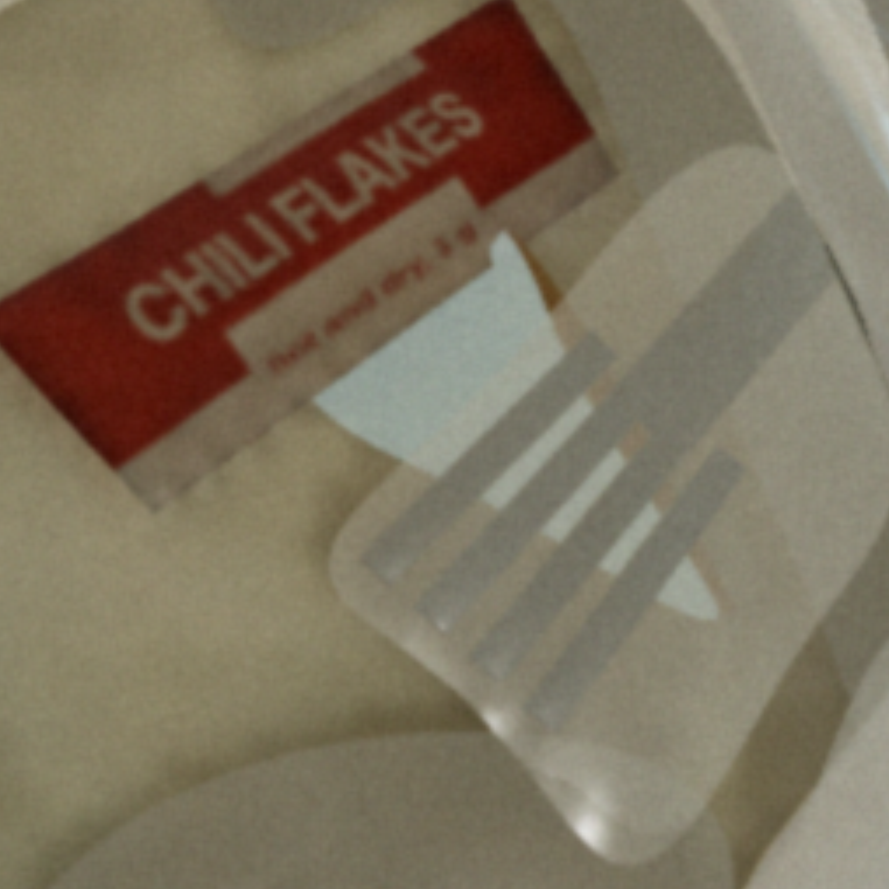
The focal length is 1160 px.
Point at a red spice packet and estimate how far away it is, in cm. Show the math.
Pixel: (421, 190)
Edge pixels: (240, 154), (367, 356)
Apparent span = √((367 - 240)² + (356 - 154)²) = 239 px
True span ≈ 2.4 cm
Depth = focal length × true span / apparent span = 1160 × 2.4 / 239 = 11.6 cm
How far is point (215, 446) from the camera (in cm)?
10.7
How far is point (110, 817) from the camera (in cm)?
9.7
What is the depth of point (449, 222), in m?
0.12
